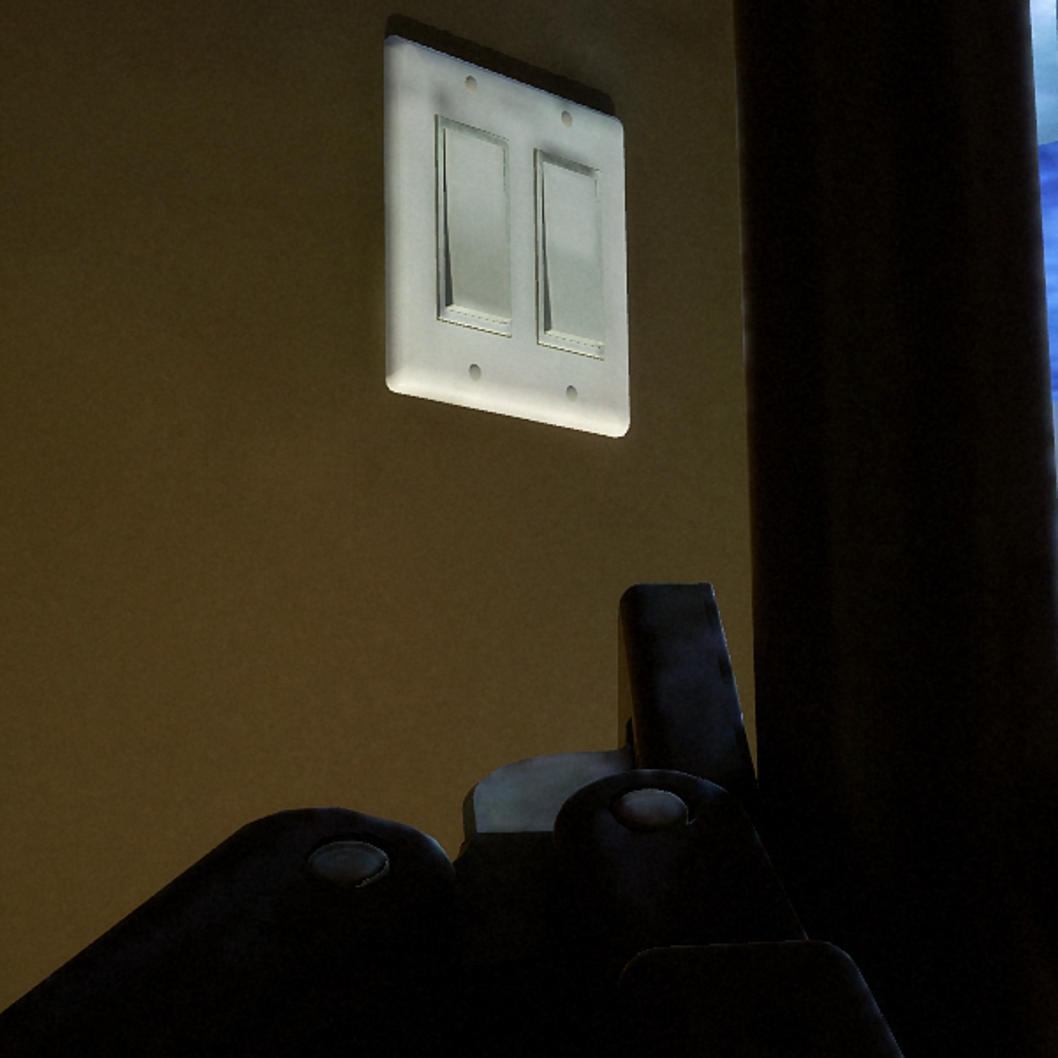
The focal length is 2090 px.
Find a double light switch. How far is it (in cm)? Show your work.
Position in the image: (440, 335)
Edges: (504, 75), (508, 415)
Span in pixels = sqrt((508 - 504)^2 + (415 - 75)^2) = 340 px
Real span: about 11.4 cm
Depth = focal length * real span / span in pixels = 2090 * 11.4 / 340 = 70.1 cm
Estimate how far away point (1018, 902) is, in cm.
13.0
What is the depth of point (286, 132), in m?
0.63
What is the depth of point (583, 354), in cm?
71.1
